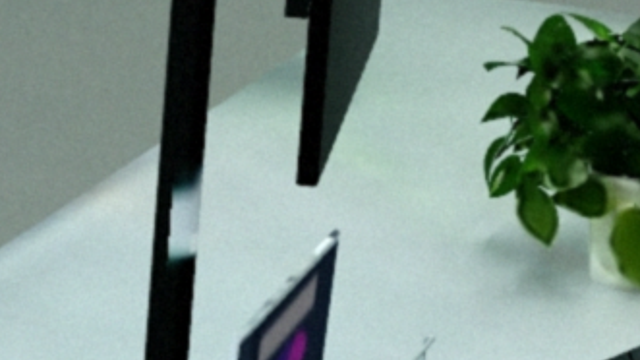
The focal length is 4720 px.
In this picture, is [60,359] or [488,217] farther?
[488,217]

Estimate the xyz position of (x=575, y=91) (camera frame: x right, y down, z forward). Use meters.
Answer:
(0.274, -0.094, 5.065)

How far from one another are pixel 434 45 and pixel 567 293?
113.4 cm

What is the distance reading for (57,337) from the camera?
4.829 m

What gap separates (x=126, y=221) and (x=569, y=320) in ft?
1.836

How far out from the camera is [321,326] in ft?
12.952

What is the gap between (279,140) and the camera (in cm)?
566.1

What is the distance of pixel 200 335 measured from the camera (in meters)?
4.866

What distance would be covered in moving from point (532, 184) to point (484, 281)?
131 millimetres

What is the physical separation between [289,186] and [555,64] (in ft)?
1.632

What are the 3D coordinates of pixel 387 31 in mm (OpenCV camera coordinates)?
(90, -196, 6248)

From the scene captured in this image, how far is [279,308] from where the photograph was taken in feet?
12.361

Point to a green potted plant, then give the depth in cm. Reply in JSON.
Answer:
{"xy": [594, 146], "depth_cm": 504.9}

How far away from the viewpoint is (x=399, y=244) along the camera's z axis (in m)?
5.246

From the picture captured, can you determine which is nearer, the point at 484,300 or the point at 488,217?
the point at 484,300

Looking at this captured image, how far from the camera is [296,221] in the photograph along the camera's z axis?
5314mm

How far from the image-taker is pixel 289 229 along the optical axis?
17.324 feet

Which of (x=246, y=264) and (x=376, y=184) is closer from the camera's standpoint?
(x=246, y=264)
